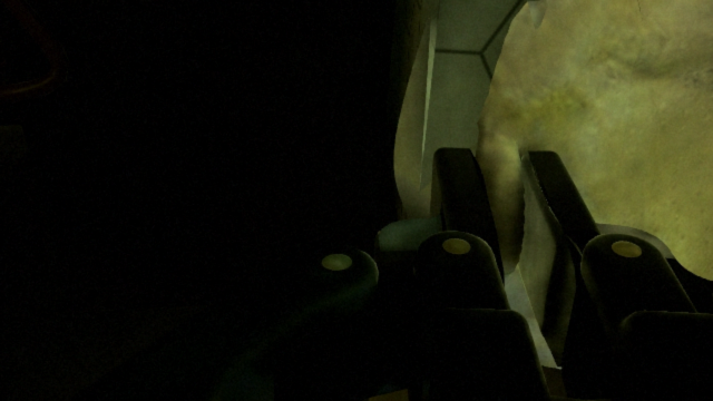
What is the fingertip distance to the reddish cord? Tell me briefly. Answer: My estimate: 21.8 cm.
